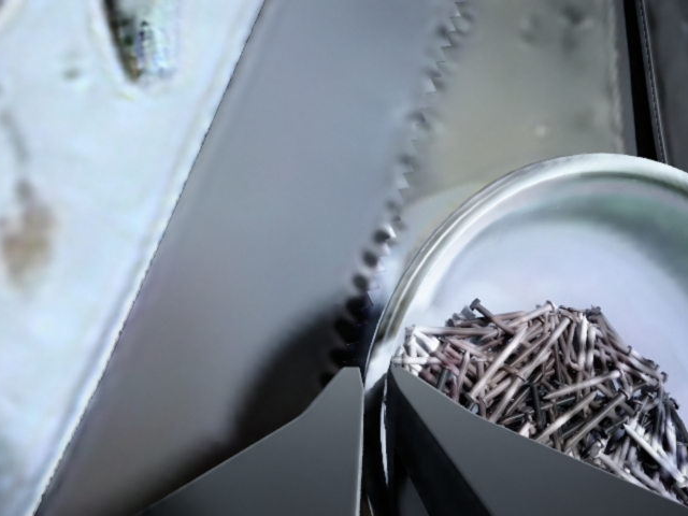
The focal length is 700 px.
Operator: Please report the distance between the lens and the spot at pixel [471, 33]. Round it.
Robot: The depth of the spot at pixel [471, 33] is 9 inches.
Operator: From this vantage point, how far off is the small nail located at [512, 345]? Round it.
Robot: The camera sees the small nail located at [512, 345] at a depth of 6 inches.
Operator: Find the depth of the spot at pixel [235, 67]. Round it.
Robot: Relative to the camera, the spot at pixel [235, 67] sits at a depth of 7 inches.
Operator: Find the depth of the spot at pixel [375, 8]. Round it.
Robot: The distance between the lens and the spot at pixel [375, 8] is 8 inches.
Operator: Do you think the spot at pixel [461, 29] or the spot at pixel [676, 251] is closer to the camera?
Robot: In the depth comparison of the spot at pixel [461, 29] and the spot at pixel [676, 251], the closer one is the spot at pixel [676, 251].
Operator: Could you estimate how far the spot at pixel [54, 232] is from the camera? Round it.
Robot: The camera sees the spot at pixel [54, 232] at a depth of 7 inches.
Operator: camera to the spot at pixel [670, 135] distance pls
Round it.
Robot: Looking through the camera, the spot at pixel [670, 135] is about 9 inches away.
Operator: How far do you reckon the small nail located at [512, 345] is from the spot at pixel [670, 135]? Round it.
Robot: The segment joining the small nail located at [512, 345] and the spot at pixel [670, 135] has a length of 5 inches.
